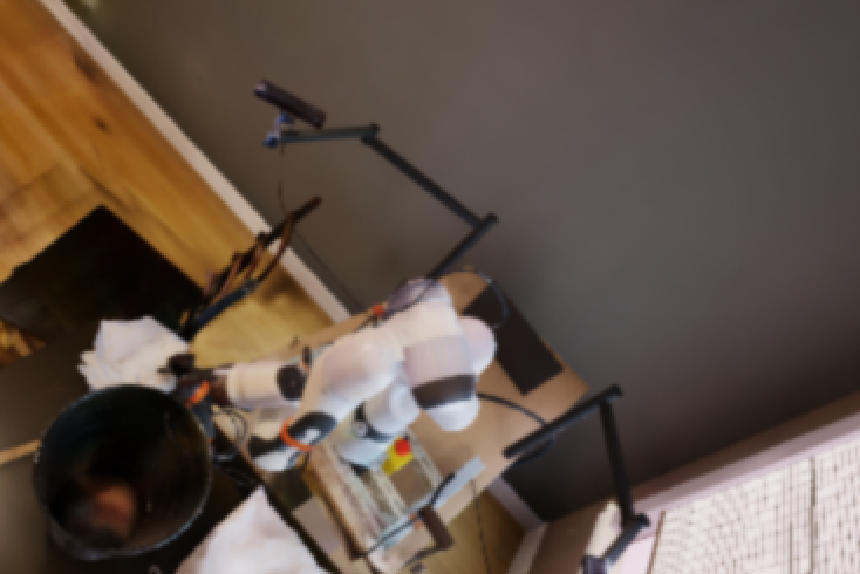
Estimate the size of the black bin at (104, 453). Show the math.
True span ≈ 27.7 cm
Opposite edges: (102, 389), (142, 550)
Span in the image = √((142 - 102)² + (550 - 389)²) = 166 px
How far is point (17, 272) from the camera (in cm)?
170.3
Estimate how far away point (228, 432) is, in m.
2.205
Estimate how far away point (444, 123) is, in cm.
212.7
